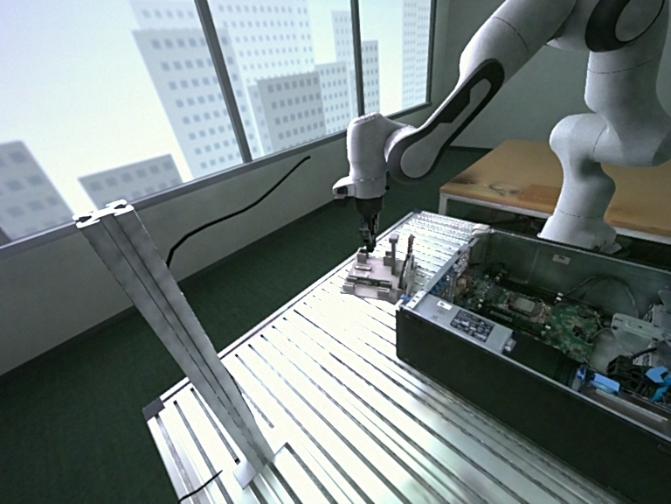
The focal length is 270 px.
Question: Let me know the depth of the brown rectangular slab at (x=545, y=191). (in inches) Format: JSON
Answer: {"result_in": 56.8}

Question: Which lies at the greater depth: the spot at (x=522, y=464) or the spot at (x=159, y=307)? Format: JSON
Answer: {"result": "spot at (x=522, y=464)"}

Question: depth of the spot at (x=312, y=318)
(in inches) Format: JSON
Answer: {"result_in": 31.4}

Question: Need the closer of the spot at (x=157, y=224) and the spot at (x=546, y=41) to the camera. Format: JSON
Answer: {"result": "spot at (x=546, y=41)"}

